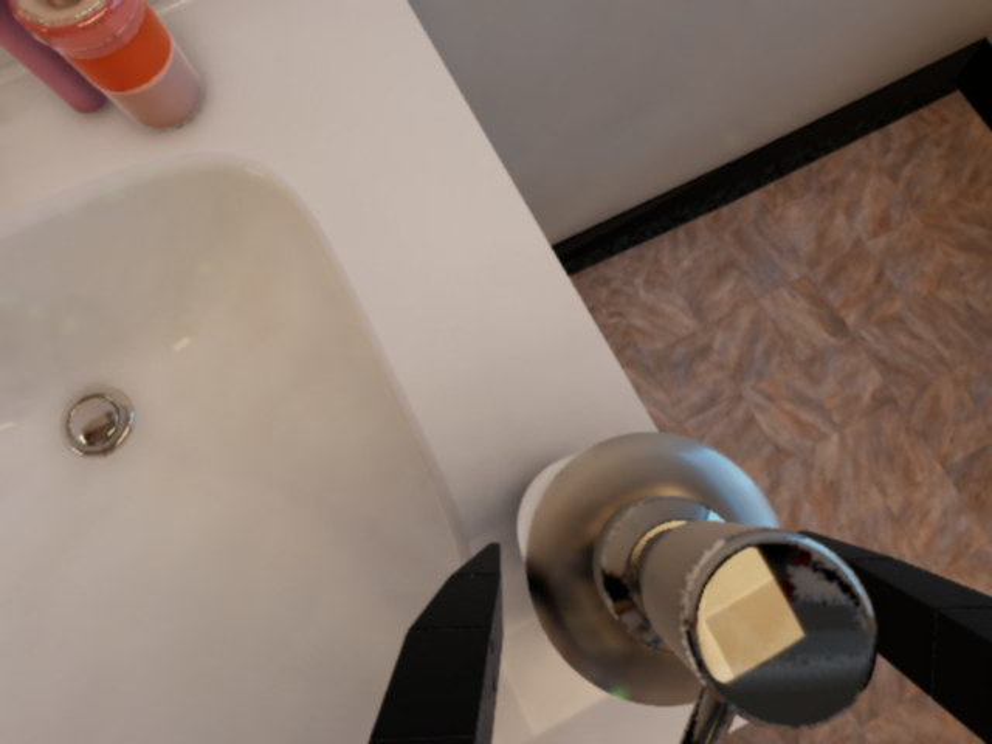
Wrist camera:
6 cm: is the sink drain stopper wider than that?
no
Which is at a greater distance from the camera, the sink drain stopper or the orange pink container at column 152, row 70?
the sink drain stopper
